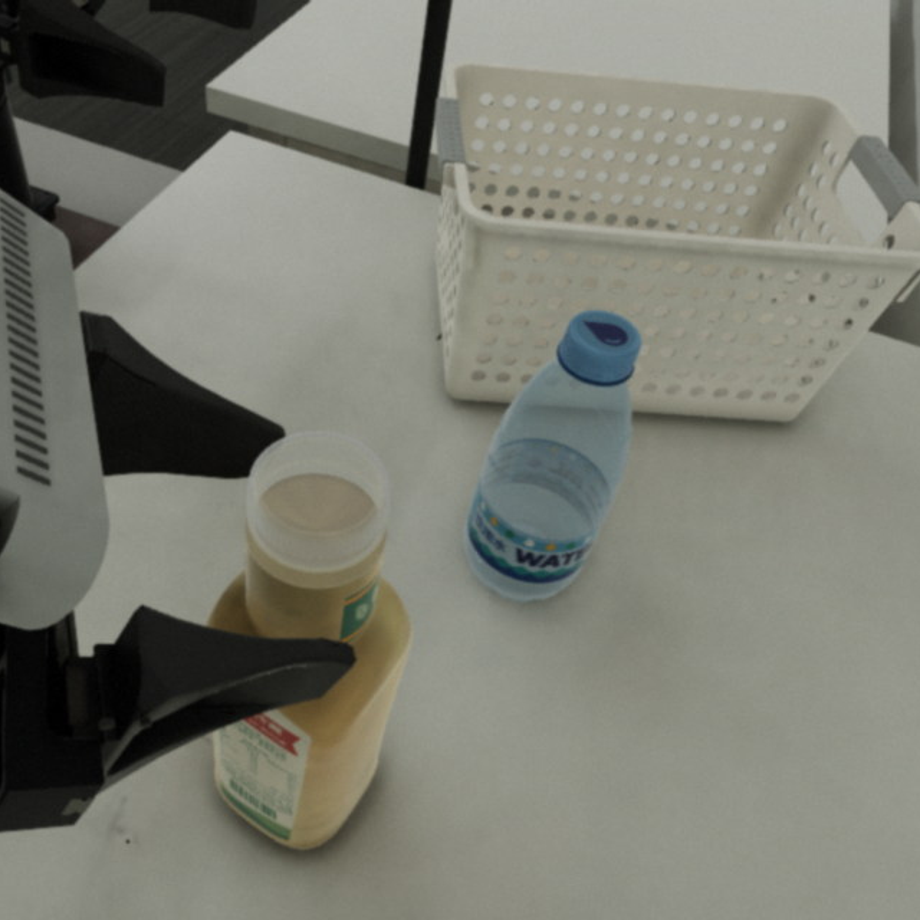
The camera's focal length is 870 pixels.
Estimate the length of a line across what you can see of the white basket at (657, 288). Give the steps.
True size ≈ 21.7 cm
Edges: (674, 413), (697, 82)
Apparent size = √((697 - 674)² + (413 - 82)²) = 332 px
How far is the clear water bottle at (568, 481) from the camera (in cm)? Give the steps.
True size ≈ 6.2 cm
Edges: (488, 451), (613, 499)
Apparent size = √((613 - 488)² + (499 - 451)²) = 134 px
Distance = focal length · true size / apparent size = 870 · 6.2 / 134 = 40.3 cm
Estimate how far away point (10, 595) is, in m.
0.116
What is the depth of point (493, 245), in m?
0.453
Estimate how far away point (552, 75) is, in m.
0.556
